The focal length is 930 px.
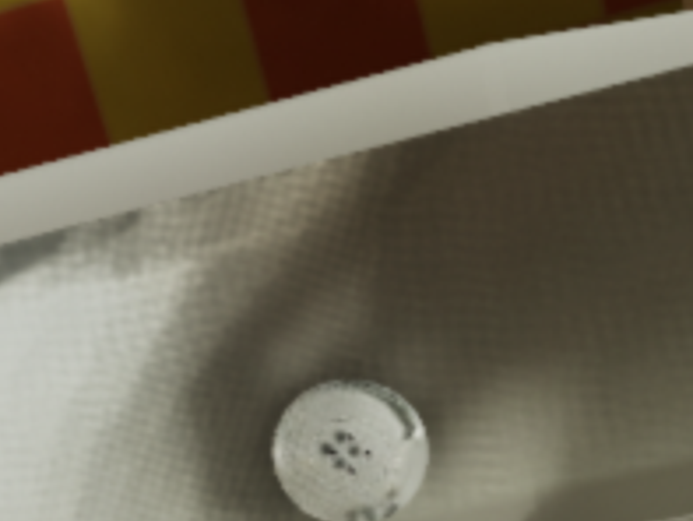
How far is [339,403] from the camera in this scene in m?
0.159

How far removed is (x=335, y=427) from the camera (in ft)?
0.524

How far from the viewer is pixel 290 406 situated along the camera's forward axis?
0.159 metres

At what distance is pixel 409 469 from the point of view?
0.160 metres

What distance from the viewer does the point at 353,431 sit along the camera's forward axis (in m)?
0.160

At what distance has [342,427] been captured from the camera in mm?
160

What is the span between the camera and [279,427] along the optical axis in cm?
15.9
